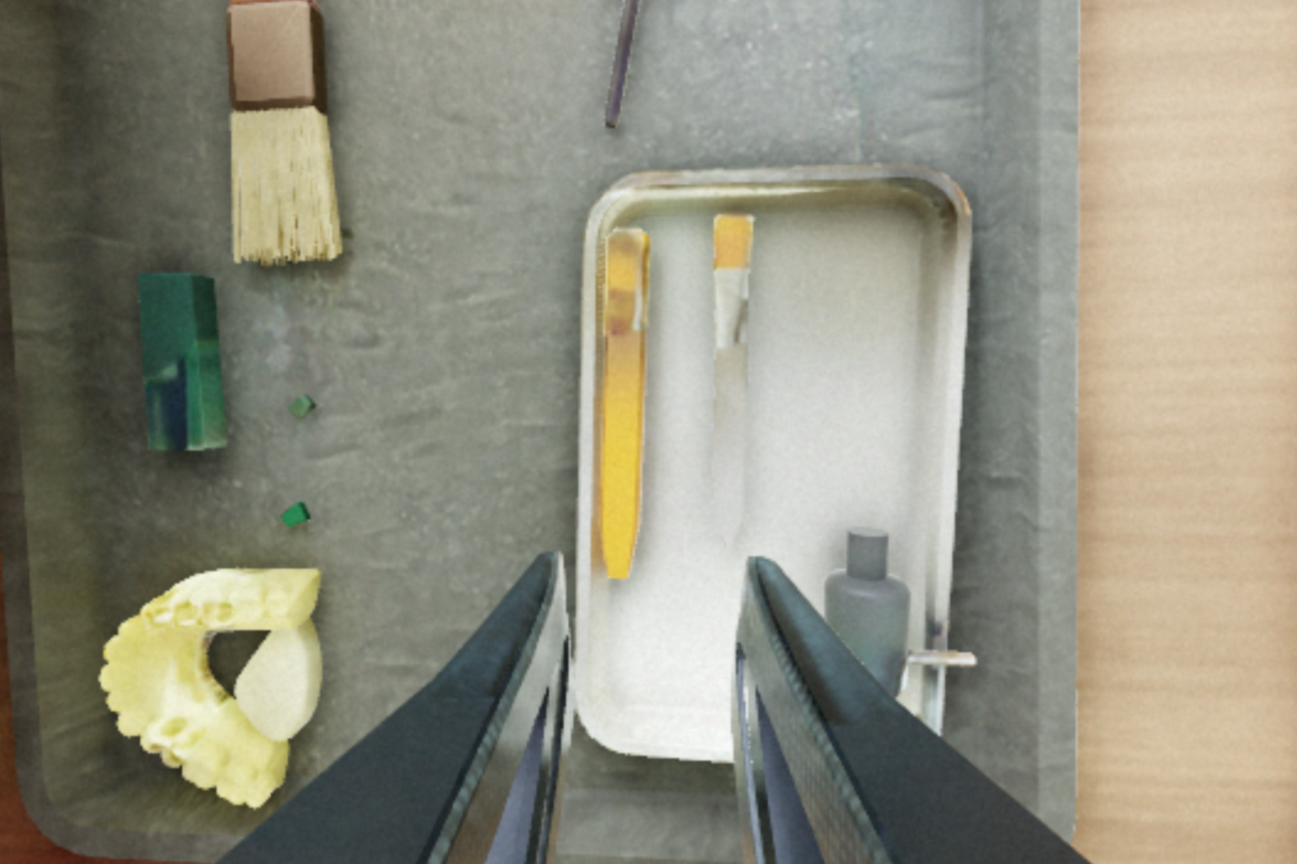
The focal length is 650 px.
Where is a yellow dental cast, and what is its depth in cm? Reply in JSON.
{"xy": [205, 720], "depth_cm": 18.5}
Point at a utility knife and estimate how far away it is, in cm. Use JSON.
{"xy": [623, 385], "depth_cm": 16.8}
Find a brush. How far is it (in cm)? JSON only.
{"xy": [269, 65], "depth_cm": 17.5}
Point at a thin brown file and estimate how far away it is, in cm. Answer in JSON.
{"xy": [611, 112], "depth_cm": 17.2}
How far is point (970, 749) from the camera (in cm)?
17.5
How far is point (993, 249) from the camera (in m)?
0.166
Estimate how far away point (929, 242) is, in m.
0.167
